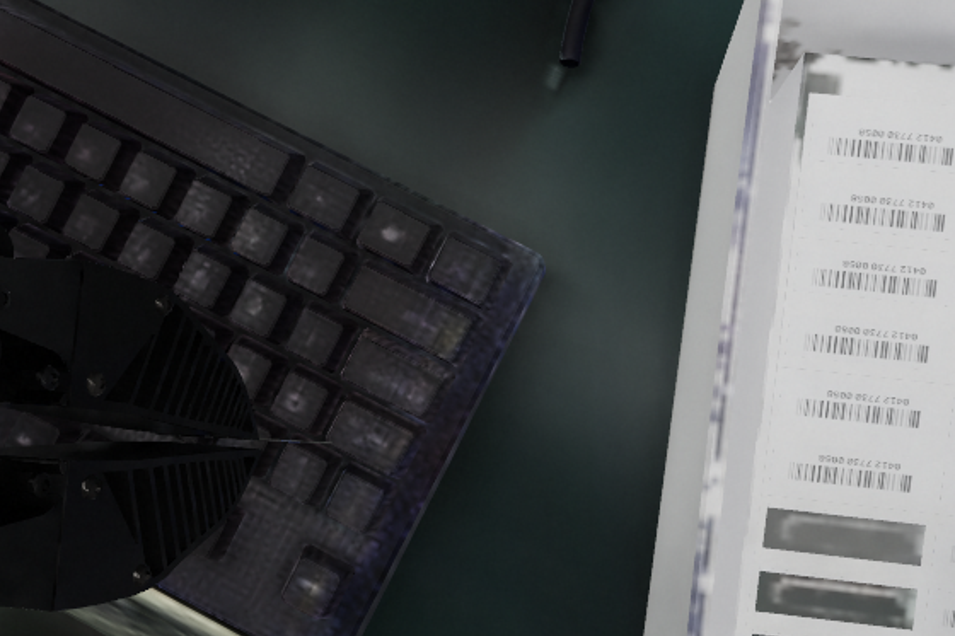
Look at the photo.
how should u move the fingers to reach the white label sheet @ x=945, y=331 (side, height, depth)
right 17.4 cm; up 2.8 cm; forward 4.2 cm
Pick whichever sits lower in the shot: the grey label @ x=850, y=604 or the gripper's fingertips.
the grey label @ x=850, y=604
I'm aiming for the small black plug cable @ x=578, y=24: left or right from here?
right
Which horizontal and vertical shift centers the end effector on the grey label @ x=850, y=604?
right 15.1 cm; down 4.1 cm
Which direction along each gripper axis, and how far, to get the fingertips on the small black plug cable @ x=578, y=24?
right 8.1 cm; up 13.1 cm; forward 7.0 cm
